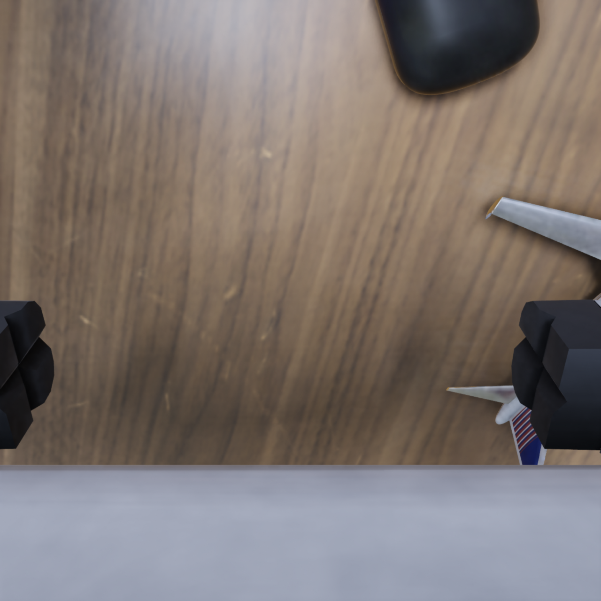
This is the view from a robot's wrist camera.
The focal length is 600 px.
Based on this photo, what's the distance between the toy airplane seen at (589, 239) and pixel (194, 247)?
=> 13.2 centimetres
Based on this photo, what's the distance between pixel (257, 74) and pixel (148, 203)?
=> 5.6 centimetres
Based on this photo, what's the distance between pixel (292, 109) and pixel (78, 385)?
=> 13.7 centimetres
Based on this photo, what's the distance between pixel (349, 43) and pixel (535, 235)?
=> 9.1 centimetres
